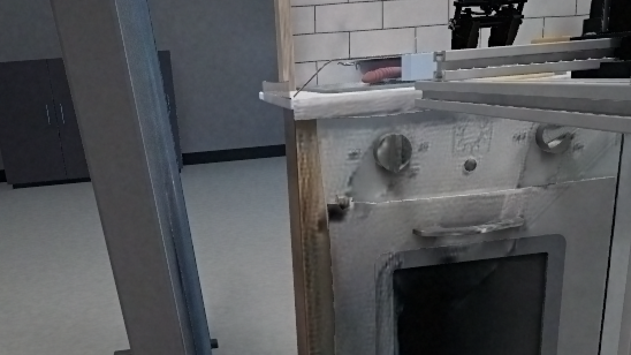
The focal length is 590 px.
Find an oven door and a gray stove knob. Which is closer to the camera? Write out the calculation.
Oven door: pixel (523, 280), depth ≈ 69.1 cm
Gray stove knob: pixel (392, 146), depth ≈ 60.6 cm
Comparison: 60.6 < 69.1
Closer to the camera: gray stove knob
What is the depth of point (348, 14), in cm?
83.8
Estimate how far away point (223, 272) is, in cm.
221.6
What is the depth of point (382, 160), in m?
0.613
